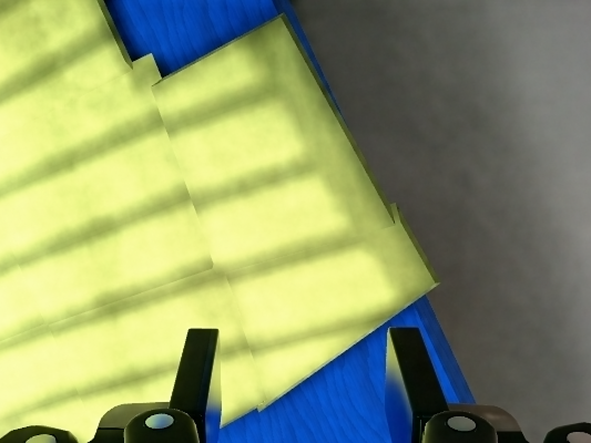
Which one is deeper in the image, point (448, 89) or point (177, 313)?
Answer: point (448, 89)
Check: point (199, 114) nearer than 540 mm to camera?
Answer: yes
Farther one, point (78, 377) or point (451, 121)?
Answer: point (451, 121)
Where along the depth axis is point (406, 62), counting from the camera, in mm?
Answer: 332 mm
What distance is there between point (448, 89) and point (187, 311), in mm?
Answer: 146 mm
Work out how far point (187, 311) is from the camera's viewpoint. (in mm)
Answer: 269 mm
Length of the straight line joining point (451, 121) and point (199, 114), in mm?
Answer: 125 mm
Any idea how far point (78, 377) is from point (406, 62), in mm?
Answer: 183 mm
